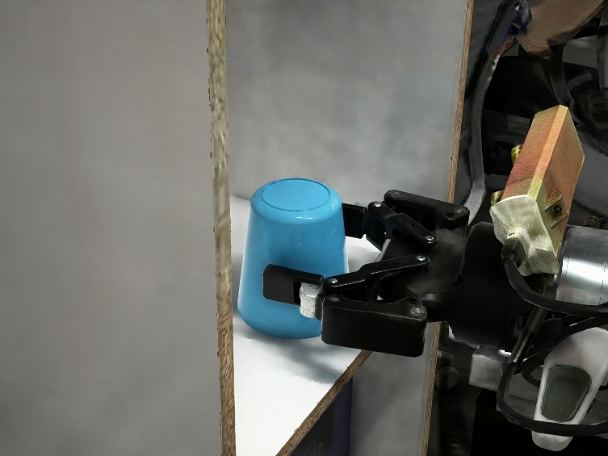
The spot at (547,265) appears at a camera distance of 49.6 centimetres.
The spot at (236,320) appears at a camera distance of 64.3 centimetres.
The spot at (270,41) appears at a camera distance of 71.3 centimetres.
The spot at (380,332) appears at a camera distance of 55.3 centimetres.
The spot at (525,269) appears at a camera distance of 50.1 centimetres.
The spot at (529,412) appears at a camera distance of 148.5 centimetres.
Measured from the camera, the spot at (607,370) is 54.8 centimetres away.
